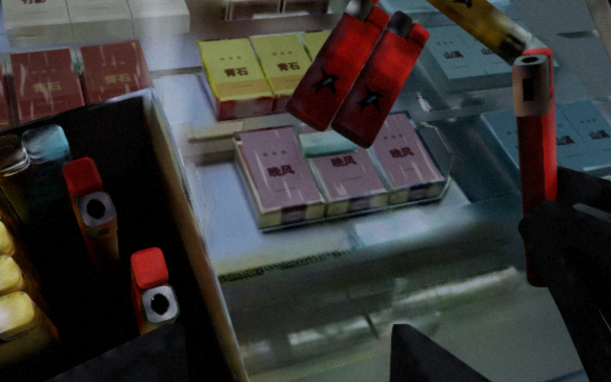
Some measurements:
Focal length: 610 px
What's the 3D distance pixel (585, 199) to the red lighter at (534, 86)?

approximately 2.2 inches

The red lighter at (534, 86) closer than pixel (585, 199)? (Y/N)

Y

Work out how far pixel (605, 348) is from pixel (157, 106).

approximately 6.5 inches

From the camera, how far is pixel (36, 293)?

approximately 8.0 inches

